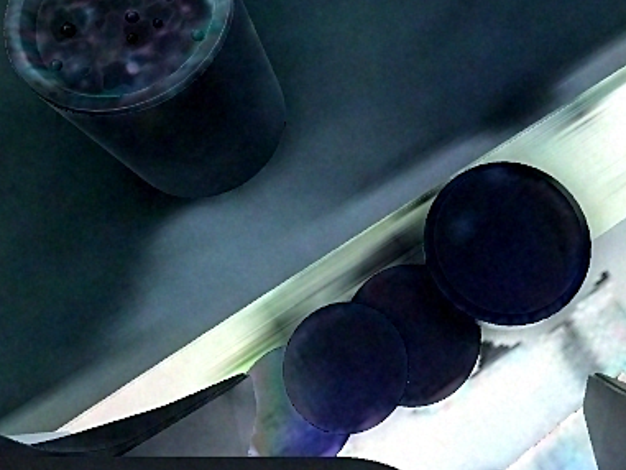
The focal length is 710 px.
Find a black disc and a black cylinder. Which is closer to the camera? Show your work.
Black disc: at (437, 362), depth: about 24.6 cm
Black cylinder: at (163, 68), depth: about 21.9 cm
Compare the depths: 21.9 < 24.6
Closer to the camera: black cylinder
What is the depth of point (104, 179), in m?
0.305
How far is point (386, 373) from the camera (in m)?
0.244
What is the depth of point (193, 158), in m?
0.254
